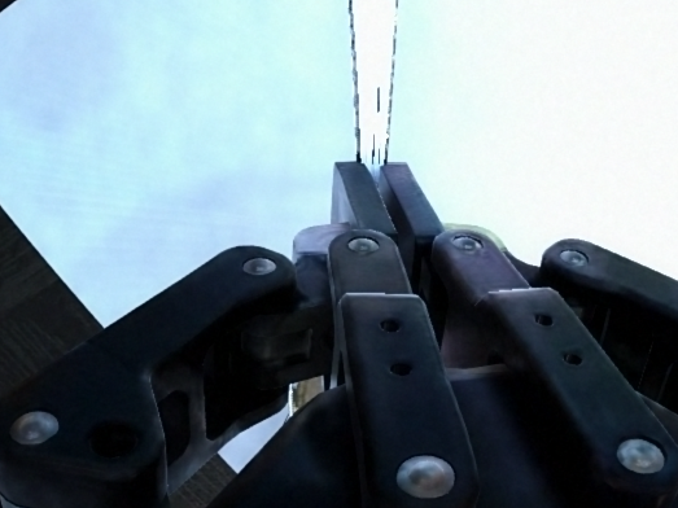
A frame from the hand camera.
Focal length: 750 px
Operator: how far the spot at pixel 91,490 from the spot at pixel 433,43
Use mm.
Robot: Around 208 millimetres.
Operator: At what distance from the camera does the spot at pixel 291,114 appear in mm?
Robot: Around 256 millimetres.
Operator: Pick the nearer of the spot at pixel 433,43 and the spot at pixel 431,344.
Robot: The spot at pixel 431,344.
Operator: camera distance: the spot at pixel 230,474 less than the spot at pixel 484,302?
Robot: Nope.
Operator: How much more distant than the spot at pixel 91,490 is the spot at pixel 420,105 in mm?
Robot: Around 183 millimetres.
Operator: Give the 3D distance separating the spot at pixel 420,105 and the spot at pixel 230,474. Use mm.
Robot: Around 1000 millimetres.
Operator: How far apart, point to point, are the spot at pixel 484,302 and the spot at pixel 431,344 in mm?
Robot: Around 16 millimetres.
